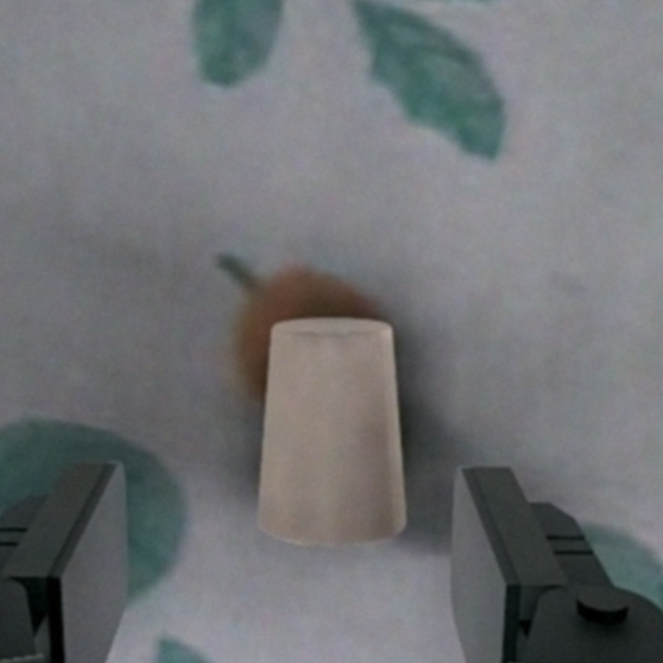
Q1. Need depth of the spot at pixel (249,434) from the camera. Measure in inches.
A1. 6.5 in

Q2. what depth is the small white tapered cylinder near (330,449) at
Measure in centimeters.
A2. 14.5 cm

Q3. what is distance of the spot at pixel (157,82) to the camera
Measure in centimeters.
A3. 15.3 cm

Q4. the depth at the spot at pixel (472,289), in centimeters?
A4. 15.9 cm

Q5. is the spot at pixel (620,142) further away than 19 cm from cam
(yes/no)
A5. No

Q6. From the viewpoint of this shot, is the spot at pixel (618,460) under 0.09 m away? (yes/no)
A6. No

